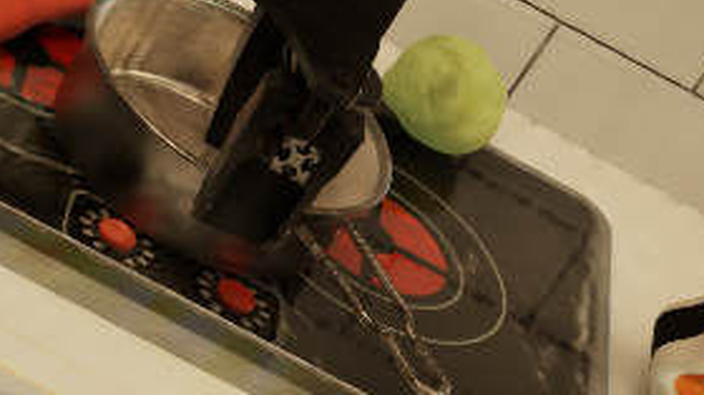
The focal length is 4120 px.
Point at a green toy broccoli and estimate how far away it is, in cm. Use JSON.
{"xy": [471, 96], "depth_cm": 125.3}
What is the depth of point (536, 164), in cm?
130.4
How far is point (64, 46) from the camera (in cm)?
119.5
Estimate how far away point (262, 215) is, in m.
1.098
